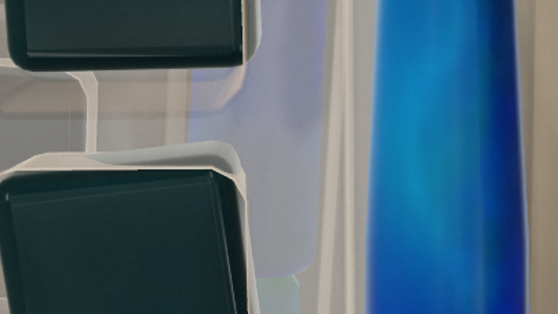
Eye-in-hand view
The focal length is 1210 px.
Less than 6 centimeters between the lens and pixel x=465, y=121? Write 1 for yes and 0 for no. 0
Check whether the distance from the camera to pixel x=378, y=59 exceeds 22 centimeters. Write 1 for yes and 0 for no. 0
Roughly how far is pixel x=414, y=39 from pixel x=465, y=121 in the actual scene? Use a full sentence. From pixel x=414, y=39 to pixel x=465, y=121 it is 0.8 centimeters.
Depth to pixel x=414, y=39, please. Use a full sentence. Pixel x=414, y=39 has a depth from the camera of 9.5 centimeters.
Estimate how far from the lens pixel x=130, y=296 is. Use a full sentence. Measured from the camera, pixel x=130, y=296 is 10.2 centimeters away.
